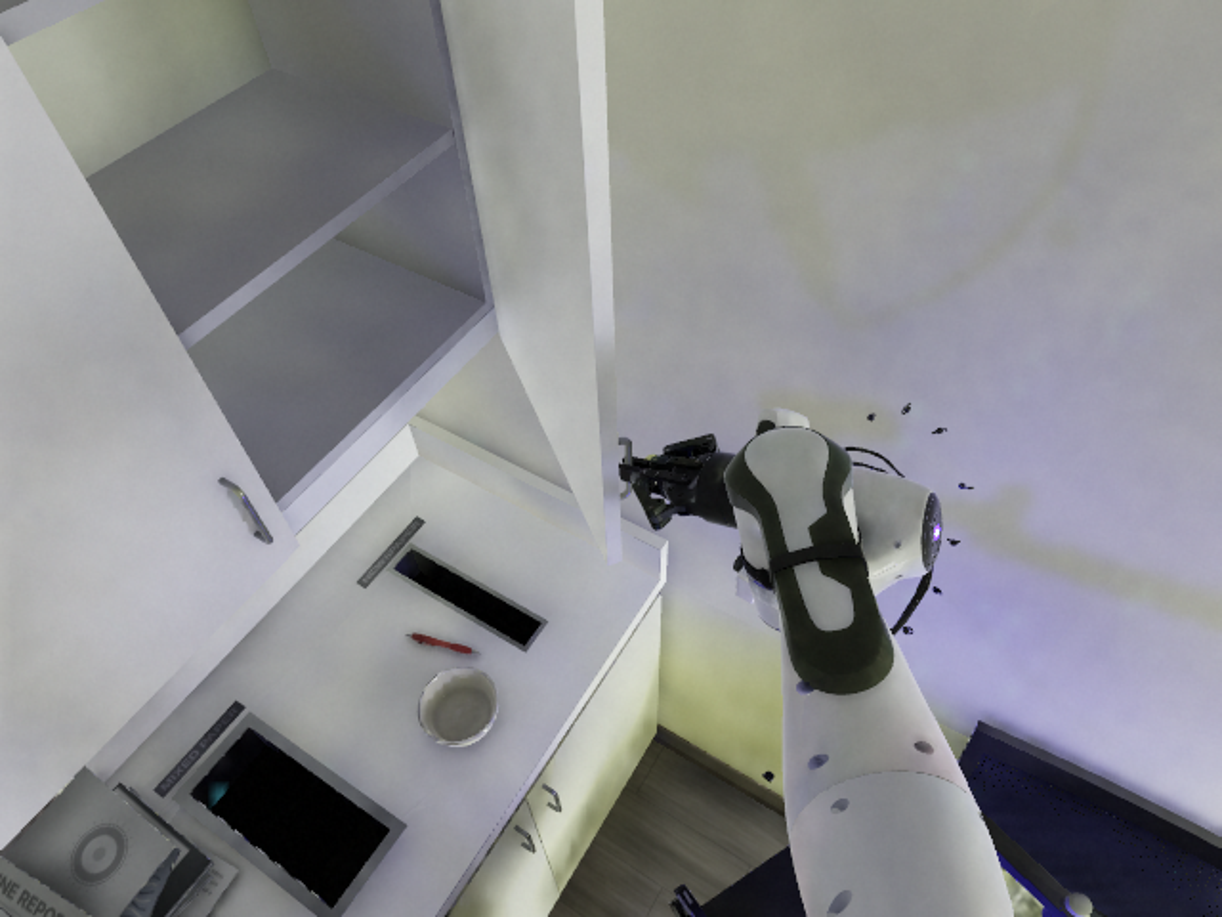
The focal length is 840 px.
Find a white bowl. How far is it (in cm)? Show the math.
Position in the image: (457, 713)
Edges: (418, 706), (498, 706)
Span in pixels = 498 - 418 = 80 px
True span ≈ 12.7 cm
Distance = focal length × true span / span in pixels = 840 × 12.7 / 80 = 133.3 cm
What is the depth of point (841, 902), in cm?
43.1
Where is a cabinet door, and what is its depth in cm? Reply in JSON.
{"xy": [548, 140], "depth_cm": 65.8}
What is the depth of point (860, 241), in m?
0.85
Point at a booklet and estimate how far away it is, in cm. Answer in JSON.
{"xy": [151, 898], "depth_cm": 117.4}
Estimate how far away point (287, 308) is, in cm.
121.9
